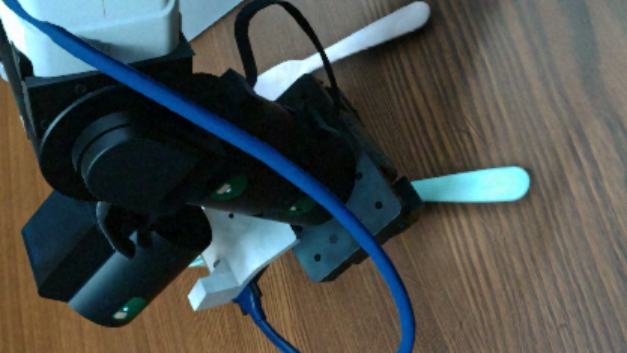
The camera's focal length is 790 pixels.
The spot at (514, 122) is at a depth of 49.5 cm.
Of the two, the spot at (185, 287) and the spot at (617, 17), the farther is the spot at (185, 287).
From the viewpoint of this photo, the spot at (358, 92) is 57.4 cm away.
